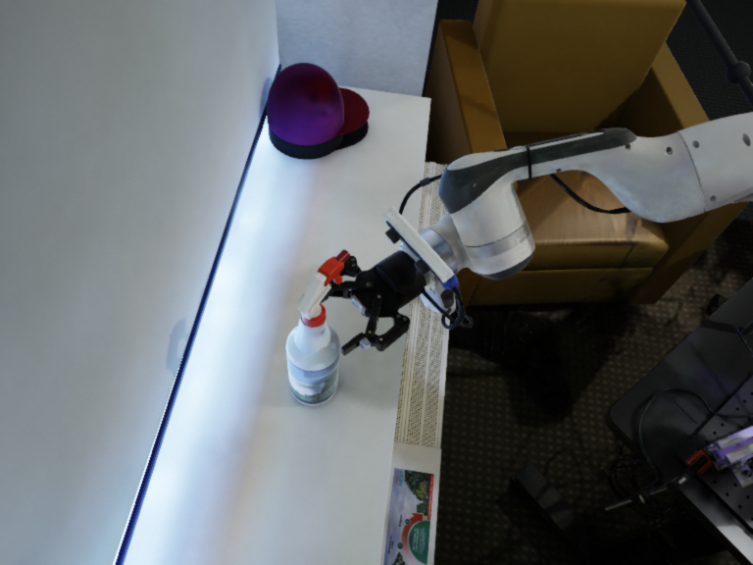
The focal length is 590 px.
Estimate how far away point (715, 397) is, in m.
1.120
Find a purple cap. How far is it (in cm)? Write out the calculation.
Position in the image: (312, 117)
Opposite edges: (272, 82), (344, 134)
Apparent size = √((344 − 272)² + (134 − 82)²) = 89 px
Actual size ≈ 18.4 cm
Depth = focal length × actual size / apparent size = 590 × 18.4 / 89 = 122.0 cm
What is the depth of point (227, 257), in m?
1.158
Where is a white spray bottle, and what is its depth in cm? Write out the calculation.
Position in the image: (305, 383)
Opposite edges: (287, 359), (338, 359)
Apparent size = 338 − 287 = 51 px
Actual size ≈ 7.8 cm
Depth = focal length × actual size / apparent size = 590 × 7.8 / 51 = 90.2 cm
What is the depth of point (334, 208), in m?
1.245
